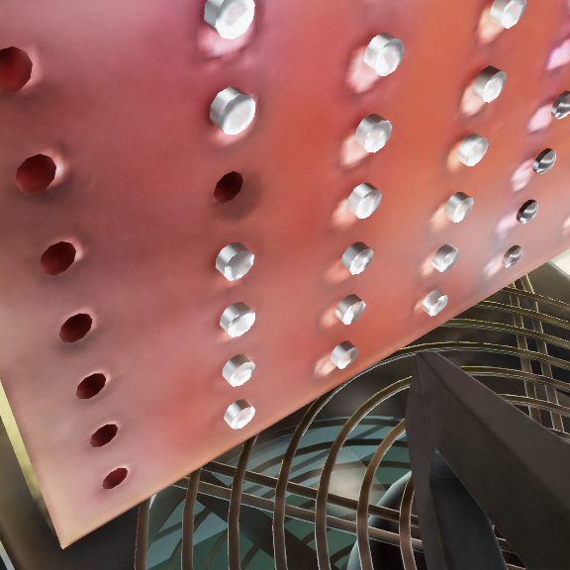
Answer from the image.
State the lateral offset of point (326,550) with respect to the gripper tips. Give it in metres. Just the number. Use signs: + is left.
-0.027
In order to align with point (332,183), should the arm translate left or right?
right
Teleop check — nudging the hand 0.031 m forward, would it still be short of point (187,37)? Write 1 for yes and 0 for no.
0
Would a 0.02 m advance of the TCP along its approach vector fall short of point (332,183)? Write 1 for yes and 0 for no.
1
